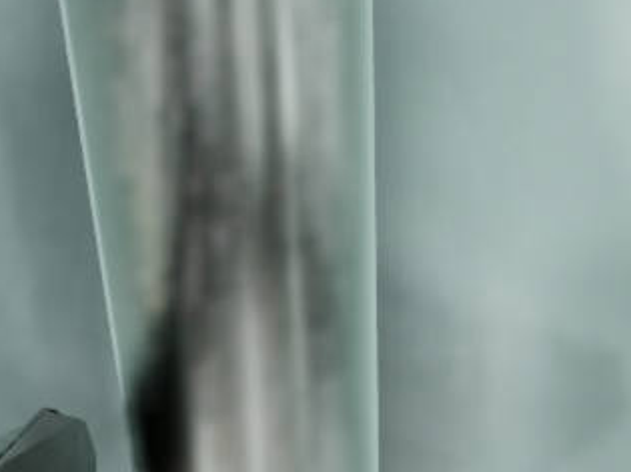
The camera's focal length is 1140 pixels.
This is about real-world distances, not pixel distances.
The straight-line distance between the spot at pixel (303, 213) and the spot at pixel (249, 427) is 3 cm.
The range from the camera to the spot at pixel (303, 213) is 12 cm.
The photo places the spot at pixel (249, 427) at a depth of 13 cm.
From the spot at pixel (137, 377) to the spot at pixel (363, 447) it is 3 cm.
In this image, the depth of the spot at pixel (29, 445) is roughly 13 cm.
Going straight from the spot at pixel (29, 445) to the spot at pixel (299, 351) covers 3 cm.
